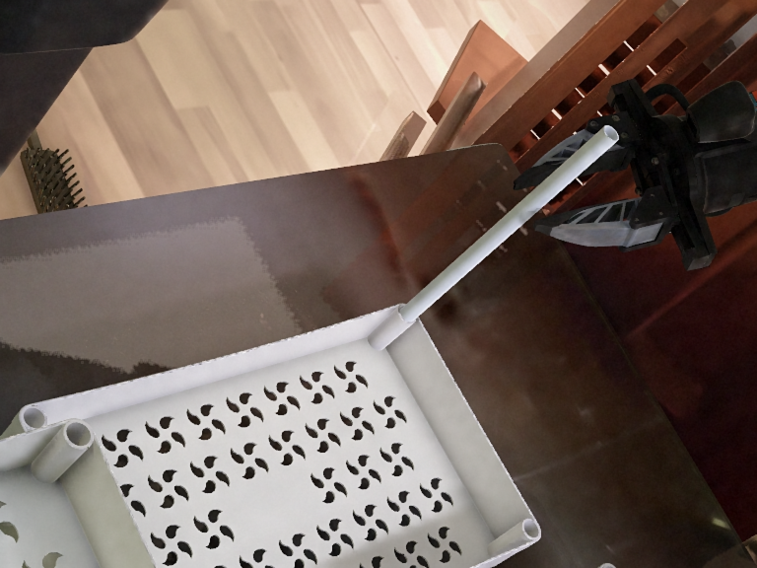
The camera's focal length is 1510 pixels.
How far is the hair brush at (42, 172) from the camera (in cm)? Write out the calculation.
Real size ~ 5.3 cm
Opposite edges: (26, 178), (64, 165)
Apparent size = sqrt((64 - 26)**2 + (178 - 165)**2) = 40 px
Distance = focal length * real size / apparent size = 1510 * 5.3 / 40 = 200.1 cm
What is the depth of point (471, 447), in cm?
112.4
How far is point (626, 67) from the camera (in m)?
1.361
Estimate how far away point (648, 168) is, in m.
1.055
